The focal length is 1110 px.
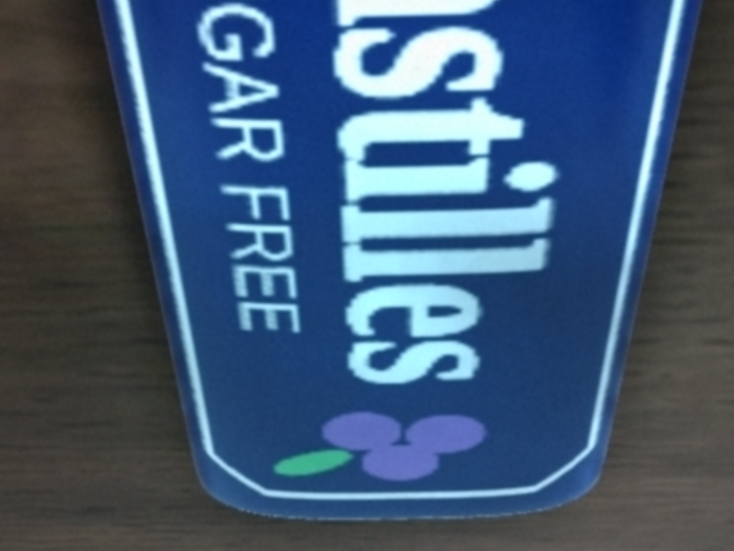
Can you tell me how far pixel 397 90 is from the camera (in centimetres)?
7.3

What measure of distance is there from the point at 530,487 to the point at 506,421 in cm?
1.0

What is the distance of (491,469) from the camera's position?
10.1 cm

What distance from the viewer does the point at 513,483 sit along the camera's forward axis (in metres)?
0.102

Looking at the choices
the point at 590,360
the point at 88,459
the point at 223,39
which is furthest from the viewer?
the point at 88,459

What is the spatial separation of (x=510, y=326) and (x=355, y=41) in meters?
0.029

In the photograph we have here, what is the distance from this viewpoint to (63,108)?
0.099 m

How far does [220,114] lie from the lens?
7.4cm

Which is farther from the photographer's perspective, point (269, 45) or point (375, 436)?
point (375, 436)

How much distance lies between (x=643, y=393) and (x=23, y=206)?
0.070m

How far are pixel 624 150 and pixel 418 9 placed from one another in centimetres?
1.9

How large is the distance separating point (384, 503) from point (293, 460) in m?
0.010

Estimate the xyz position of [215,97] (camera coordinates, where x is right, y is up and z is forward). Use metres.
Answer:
(-0.010, 0.012, 0.074)

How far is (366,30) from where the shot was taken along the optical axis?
70mm

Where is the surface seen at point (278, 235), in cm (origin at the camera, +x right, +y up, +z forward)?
(-0.6, 0.3, 8.1)

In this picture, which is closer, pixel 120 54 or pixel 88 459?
pixel 120 54

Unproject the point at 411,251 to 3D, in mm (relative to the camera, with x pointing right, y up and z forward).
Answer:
(3, 2, 82)

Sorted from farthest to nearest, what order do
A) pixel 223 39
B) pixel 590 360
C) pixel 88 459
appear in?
pixel 88 459, pixel 590 360, pixel 223 39

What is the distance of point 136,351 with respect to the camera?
0.397 feet

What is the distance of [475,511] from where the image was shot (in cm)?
10.5

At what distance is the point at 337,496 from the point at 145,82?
4.6 centimetres

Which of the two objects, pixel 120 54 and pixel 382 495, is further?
pixel 382 495

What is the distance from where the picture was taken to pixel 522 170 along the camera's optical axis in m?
0.077
